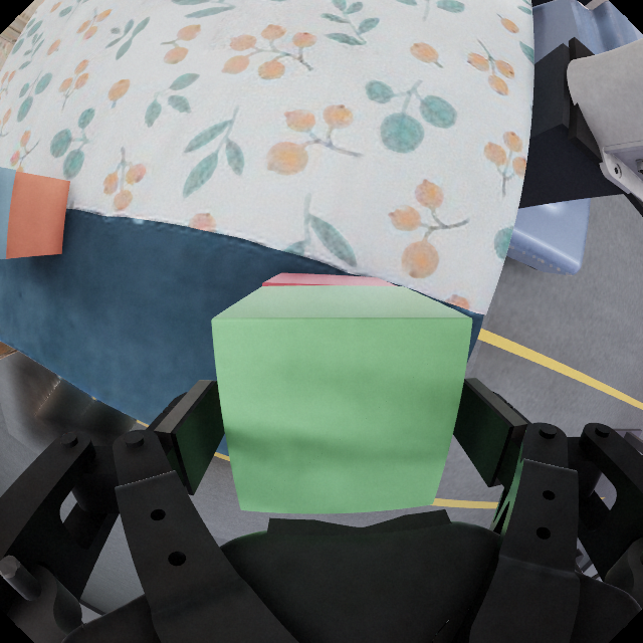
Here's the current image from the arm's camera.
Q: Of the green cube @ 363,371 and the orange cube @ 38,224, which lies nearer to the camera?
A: the green cube
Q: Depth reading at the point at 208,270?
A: ~21 cm
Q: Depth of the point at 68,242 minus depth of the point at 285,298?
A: ~10 cm
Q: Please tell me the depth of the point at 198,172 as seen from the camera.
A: ~19 cm
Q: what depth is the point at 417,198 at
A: ~20 cm
